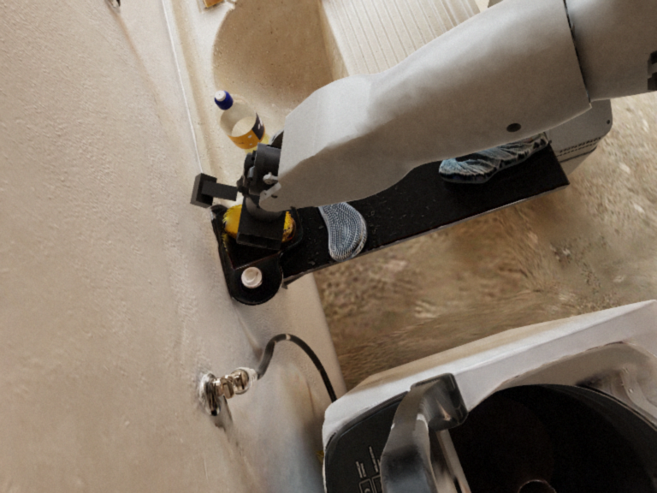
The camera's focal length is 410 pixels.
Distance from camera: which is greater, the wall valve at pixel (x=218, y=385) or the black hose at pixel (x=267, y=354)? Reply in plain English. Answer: Given the wall valve at pixel (x=218, y=385) and the black hose at pixel (x=267, y=354), the farther one from the lens is the black hose.
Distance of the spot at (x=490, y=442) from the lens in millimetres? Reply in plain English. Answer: In camera coordinates, the spot at (x=490, y=442) has a depth of 1041 mm.
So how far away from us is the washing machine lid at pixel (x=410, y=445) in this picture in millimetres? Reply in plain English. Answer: The washing machine lid at pixel (x=410, y=445) sits 277 mm from the camera.
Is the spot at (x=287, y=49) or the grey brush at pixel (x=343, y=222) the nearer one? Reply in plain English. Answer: In the comparison between the spot at (x=287, y=49) and the grey brush at pixel (x=343, y=222), the closer to the camera is the grey brush at pixel (x=343, y=222).
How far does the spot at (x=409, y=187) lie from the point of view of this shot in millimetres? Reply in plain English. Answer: The spot at (x=409, y=187) appears at a camera distance of 721 mm.
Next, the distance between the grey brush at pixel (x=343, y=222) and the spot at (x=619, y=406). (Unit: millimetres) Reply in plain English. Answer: The vector from the grey brush at pixel (x=343, y=222) to the spot at (x=619, y=406) has a length of 562 mm.
